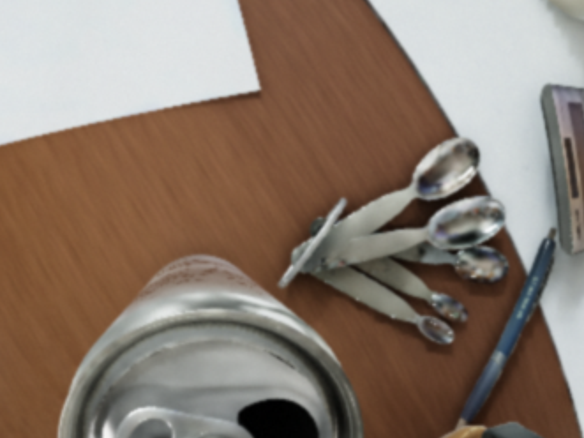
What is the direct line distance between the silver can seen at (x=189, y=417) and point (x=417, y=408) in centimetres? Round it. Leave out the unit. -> 21
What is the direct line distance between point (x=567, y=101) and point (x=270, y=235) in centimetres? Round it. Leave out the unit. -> 20
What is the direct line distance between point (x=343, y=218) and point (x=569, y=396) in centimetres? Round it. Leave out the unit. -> 22
